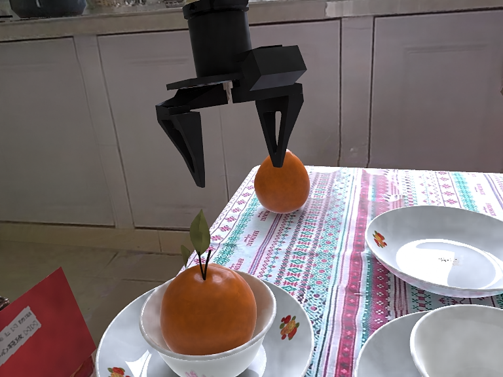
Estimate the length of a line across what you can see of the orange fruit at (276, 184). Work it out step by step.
Physical span ≈ 7.8 cm
Opposite edges: (255, 192), (307, 174)
Apparent span = √((307 - 255)² + (192 - 174)²) = 55 px
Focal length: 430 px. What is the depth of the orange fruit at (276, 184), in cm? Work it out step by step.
Distance = focal length · physical span / apparent span = 430 · 7.8 / 55 = 61.0 cm
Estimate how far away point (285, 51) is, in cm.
33.7
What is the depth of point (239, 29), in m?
0.391
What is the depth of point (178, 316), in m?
0.318
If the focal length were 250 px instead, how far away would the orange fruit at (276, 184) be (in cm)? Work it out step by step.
Distance = focal length · physical span / apparent span = 250 · 7.8 / 55 = 35.5 cm
